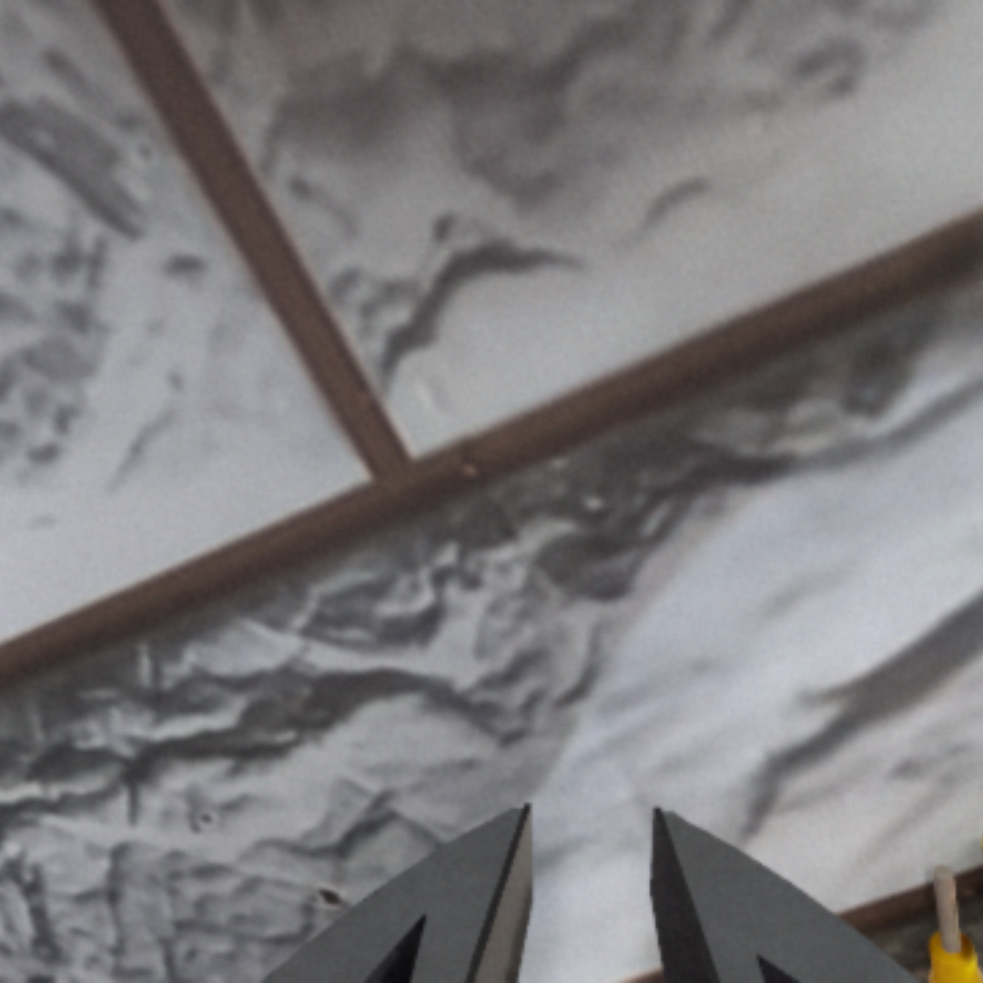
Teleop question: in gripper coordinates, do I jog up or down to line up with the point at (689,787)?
Down
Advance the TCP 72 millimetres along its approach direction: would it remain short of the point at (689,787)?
No
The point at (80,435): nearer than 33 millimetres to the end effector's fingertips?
No
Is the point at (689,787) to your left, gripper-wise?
No
